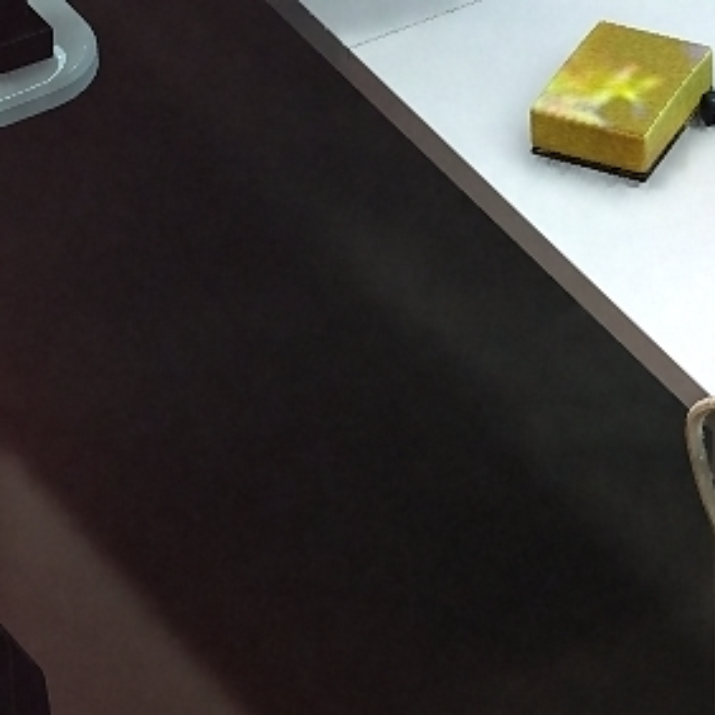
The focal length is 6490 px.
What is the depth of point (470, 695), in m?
4.49
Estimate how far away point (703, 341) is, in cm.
358.4
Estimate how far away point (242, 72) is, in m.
5.06
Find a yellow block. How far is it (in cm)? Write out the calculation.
Pixel: (619, 82)
Opposite edges: (550, 82), (694, 118)
Size in the image = sqrt((694 - 550)^2 + (118 - 82)^2) = 148 px
Actual size: about 8.8 cm
Depth = focal length * actual size / size in the image = 6490 * 8.8 / 148 = 385.9 cm
